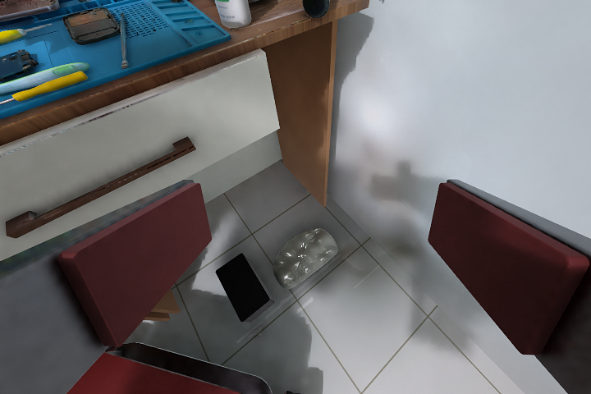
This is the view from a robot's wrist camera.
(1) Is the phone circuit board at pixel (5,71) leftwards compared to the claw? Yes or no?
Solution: Yes.
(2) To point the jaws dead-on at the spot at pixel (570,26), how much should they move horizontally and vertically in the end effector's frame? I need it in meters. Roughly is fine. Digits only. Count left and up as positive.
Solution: -0.29, 0.13
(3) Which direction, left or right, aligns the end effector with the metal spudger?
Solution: left
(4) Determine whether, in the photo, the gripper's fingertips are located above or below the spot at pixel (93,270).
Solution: Above.
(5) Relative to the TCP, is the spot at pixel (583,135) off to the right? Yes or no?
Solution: Yes.
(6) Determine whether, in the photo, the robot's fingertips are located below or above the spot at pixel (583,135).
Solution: Below.
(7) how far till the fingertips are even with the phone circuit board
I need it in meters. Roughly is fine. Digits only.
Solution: 0.20
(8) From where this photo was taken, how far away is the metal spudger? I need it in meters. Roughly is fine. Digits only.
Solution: 0.25
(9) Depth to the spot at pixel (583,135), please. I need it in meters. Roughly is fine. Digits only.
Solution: 0.29
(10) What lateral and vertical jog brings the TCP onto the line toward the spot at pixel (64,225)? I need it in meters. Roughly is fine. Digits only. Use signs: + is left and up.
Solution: 0.34, -0.11
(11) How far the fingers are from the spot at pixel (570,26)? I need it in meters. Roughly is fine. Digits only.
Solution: 0.40
